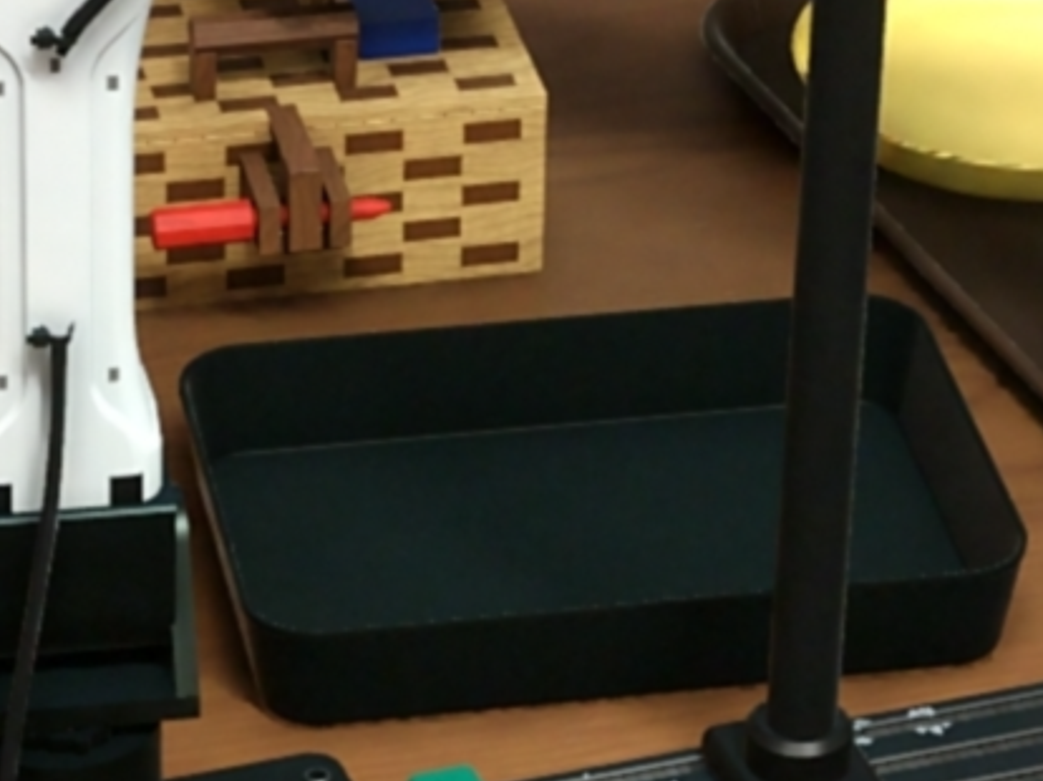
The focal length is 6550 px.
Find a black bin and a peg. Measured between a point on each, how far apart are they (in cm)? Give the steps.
Black bin: pixel (656, 550), depth ≈ 226.5 cm
Peg: pixel (190, 222), depth ≈ 234.2 cm
Offset in the image plane ≈ 20.3 cm
Depth offset = 234.2 - 226.5 = 7.7 cm
Straight-line distance = √(offset in the image plane² + depth offset²) = √(20.3² + 7.7²) = 21.7 cm
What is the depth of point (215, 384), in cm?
229.5
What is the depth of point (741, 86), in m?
2.55
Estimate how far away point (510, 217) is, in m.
2.41
